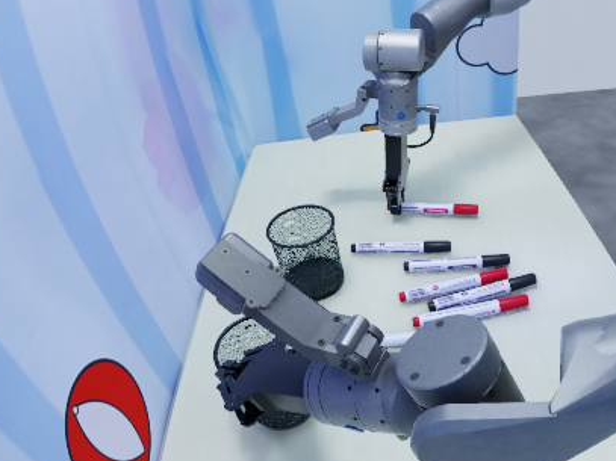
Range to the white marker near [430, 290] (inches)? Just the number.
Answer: 23.9
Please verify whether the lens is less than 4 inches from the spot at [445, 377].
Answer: no
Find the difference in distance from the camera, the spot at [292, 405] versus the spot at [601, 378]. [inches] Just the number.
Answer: 6.5
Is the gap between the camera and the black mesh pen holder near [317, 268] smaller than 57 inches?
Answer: yes
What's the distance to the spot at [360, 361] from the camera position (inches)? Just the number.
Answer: 11.3
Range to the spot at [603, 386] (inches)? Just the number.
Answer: 7.8
